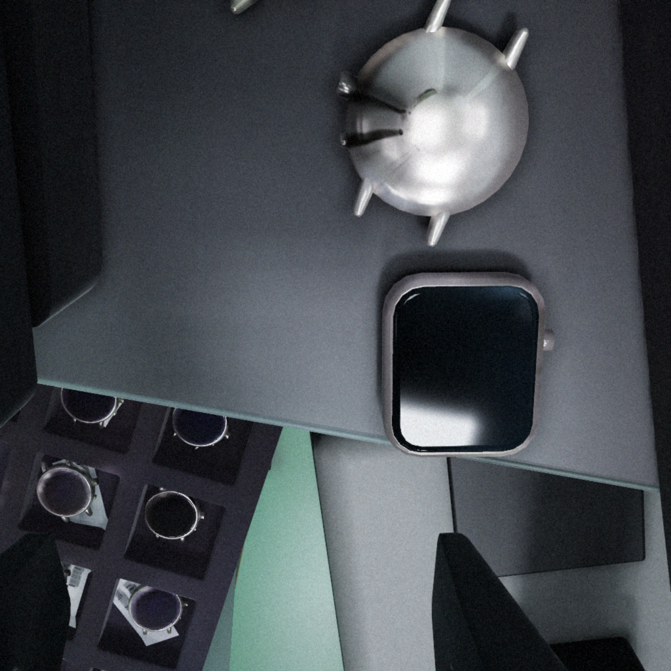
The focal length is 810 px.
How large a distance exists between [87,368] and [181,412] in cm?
36.3

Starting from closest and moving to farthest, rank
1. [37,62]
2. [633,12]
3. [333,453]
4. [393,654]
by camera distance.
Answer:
[37,62]
[633,12]
[333,453]
[393,654]

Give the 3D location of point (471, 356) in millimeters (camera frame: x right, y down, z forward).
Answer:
(31, 5, 184)

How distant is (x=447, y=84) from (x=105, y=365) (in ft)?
0.338

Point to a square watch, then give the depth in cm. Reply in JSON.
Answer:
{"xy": [431, 384], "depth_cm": 18.6}

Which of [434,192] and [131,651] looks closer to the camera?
[434,192]

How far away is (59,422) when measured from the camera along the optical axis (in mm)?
558

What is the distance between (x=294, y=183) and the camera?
185 mm

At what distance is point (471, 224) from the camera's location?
0.188 meters

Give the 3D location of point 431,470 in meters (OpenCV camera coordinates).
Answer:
(0.099, 0.140, 0.833)

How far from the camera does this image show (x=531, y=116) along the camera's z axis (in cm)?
18.2

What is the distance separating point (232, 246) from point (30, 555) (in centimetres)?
11.0

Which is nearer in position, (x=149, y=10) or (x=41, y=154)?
(x=41, y=154)

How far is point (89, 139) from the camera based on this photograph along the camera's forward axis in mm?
177

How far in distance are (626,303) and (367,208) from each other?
66 millimetres

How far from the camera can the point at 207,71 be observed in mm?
179

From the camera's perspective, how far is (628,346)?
0.643 ft

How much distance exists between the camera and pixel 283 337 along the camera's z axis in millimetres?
195
